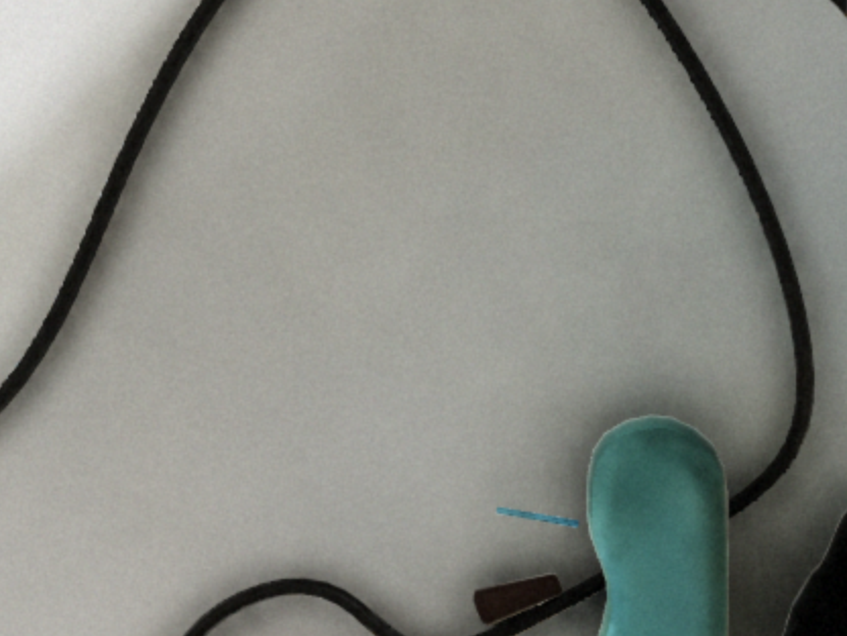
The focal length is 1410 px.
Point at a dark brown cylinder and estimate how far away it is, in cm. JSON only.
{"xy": [528, 596], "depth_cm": 27.3}
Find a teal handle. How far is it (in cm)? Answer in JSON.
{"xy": [634, 535], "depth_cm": 25.4}
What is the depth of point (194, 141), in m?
0.263
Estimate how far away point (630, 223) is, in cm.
26.6
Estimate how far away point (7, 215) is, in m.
0.266
